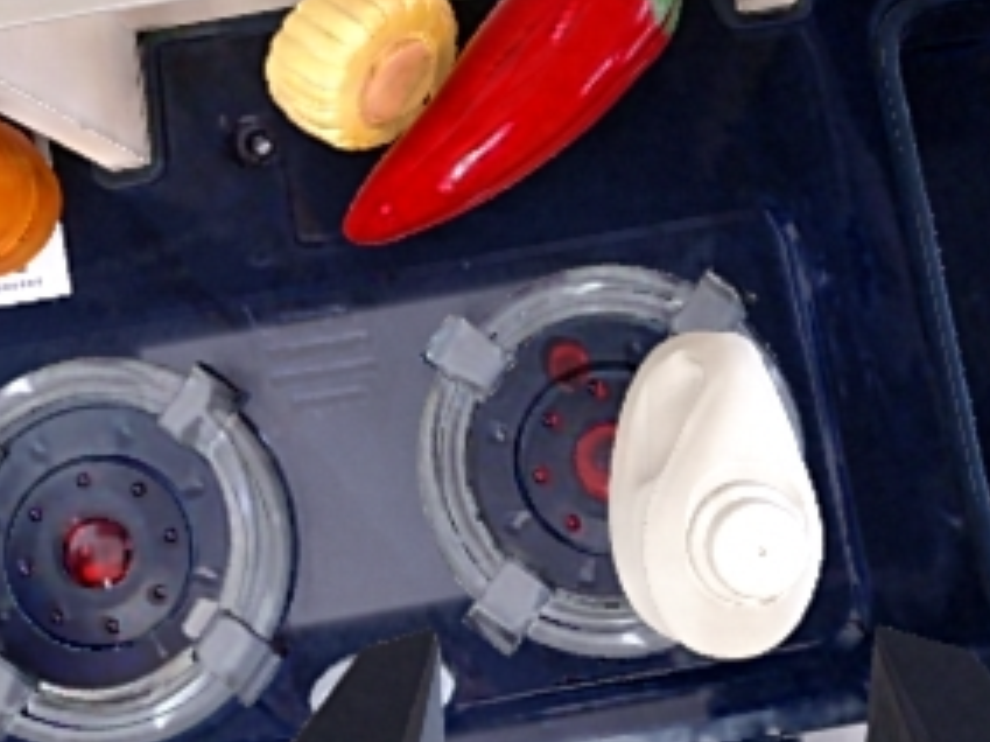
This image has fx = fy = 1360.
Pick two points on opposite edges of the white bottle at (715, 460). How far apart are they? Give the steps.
Actual size: about 5.3 cm
Edge pixels: (715, 332), (715, 658)
Apparent size = 658 - 332 = 326 px
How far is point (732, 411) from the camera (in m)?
0.204
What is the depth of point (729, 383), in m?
0.209
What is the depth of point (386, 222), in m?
0.280
